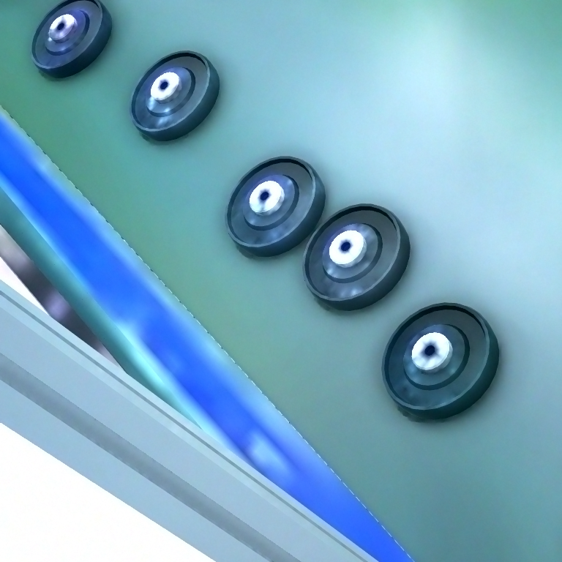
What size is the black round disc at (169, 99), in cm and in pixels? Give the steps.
True size ≈ 7.5 cm
Opposite edges: (139, 130), (209, 61)
Size in pixels = √((209 - 139)² + (130 - 61)²) = 98 px
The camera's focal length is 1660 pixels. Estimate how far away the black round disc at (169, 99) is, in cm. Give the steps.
Distance = focal length · true size / size in pixels = 1660 · 7.5 / 98 = 127.0 cm
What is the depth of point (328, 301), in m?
1.095
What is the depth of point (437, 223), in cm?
109.8
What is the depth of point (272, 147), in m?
1.210
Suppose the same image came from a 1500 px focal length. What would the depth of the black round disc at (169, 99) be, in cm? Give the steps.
Distance = focal length · true size / size in pixels = 1500 · 7.5 / 98 = 114.8 cm
